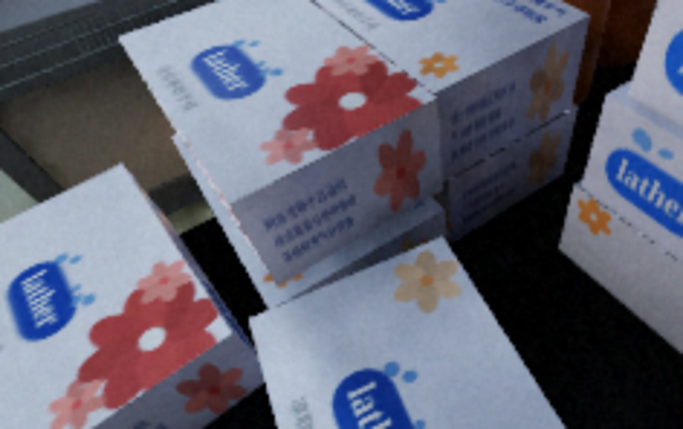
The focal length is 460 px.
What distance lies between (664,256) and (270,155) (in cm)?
11.1

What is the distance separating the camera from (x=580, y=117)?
20.7 centimetres

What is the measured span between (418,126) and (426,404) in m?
0.073

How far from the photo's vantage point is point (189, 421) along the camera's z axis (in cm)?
14.8

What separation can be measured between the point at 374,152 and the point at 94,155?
5.124 ft

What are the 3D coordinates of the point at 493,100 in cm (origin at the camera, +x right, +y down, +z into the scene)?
(4.9, -3.5, 13.9)

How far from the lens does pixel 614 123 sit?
0.113m

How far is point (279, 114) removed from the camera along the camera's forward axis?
0.441 feet

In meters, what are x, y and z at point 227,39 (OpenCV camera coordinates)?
(-0.032, -0.055, 0.167)

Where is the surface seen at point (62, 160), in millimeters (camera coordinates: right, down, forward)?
(-726, -132, 1505)

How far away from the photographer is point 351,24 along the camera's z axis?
15.9cm

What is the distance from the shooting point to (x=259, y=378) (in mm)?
156

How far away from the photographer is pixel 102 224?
17.8 cm

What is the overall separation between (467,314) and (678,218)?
0.061m

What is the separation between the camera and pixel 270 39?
16.2 cm

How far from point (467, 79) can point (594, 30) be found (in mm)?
99

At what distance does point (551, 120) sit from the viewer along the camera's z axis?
6.28 inches
